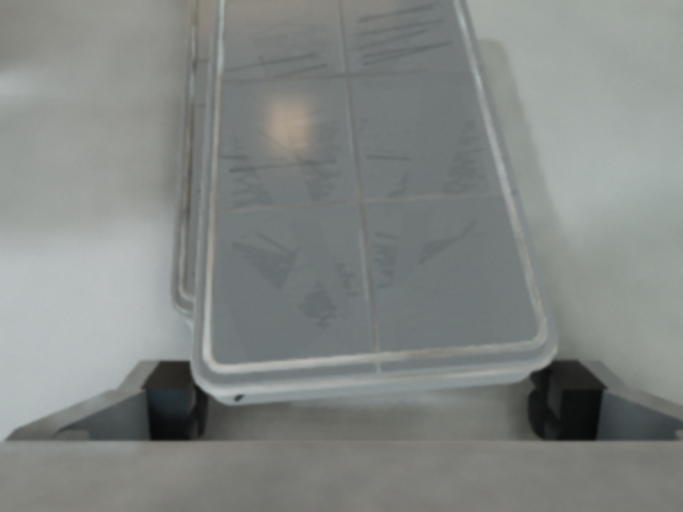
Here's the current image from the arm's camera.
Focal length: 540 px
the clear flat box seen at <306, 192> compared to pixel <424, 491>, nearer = pixel <424, 491>
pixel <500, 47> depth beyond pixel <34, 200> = 4 cm
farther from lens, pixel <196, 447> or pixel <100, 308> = pixel <100, 308>
